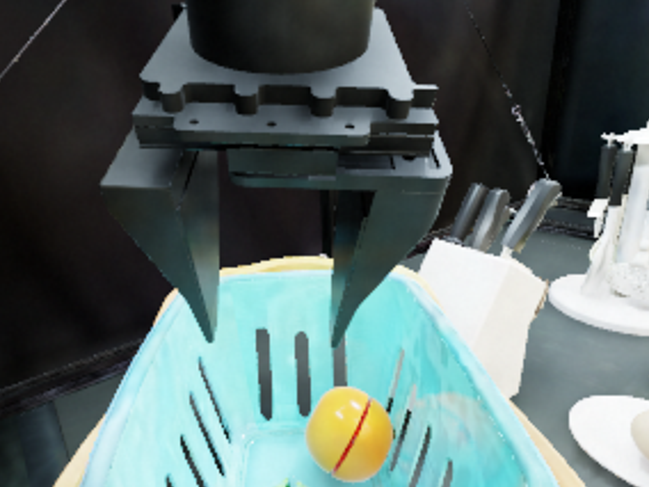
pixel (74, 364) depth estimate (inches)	16.0
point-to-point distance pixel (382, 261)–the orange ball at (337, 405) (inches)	7.3
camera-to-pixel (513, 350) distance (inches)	14.6
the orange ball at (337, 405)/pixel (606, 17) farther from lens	pixel (606, 17)
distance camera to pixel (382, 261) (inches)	5.5
